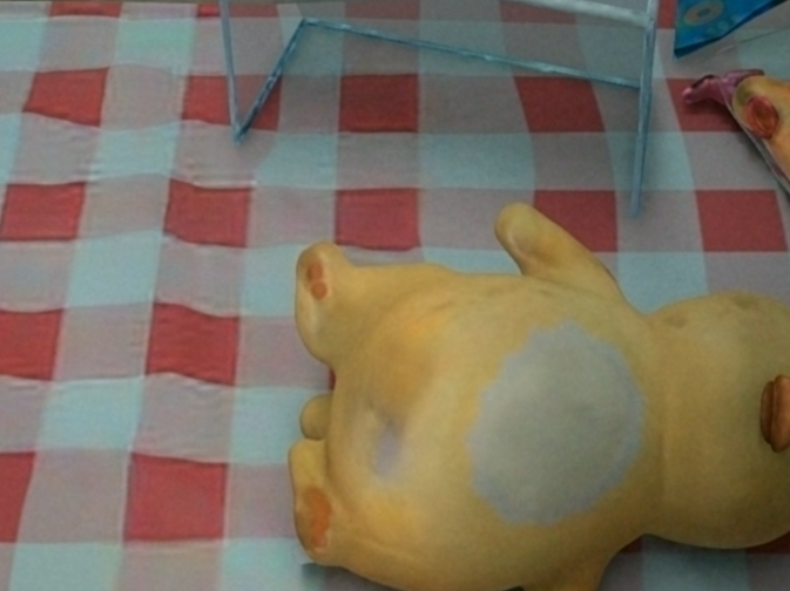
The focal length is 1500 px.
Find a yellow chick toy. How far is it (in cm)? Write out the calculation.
Location: (545, 399)
Edges: (306, 348), (787, 531)
Apparent size = sqrt((787 - 306)^2 + (531 - 348)^2) = 515 px
Physical size ≈ 18.9 cm
Distance = focal length * physical size / apparent size = 1500 * 18.9 / 515 = 55.0 cm
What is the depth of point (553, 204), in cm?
71.9
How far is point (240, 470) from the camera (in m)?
0.625
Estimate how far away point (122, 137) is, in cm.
76.2
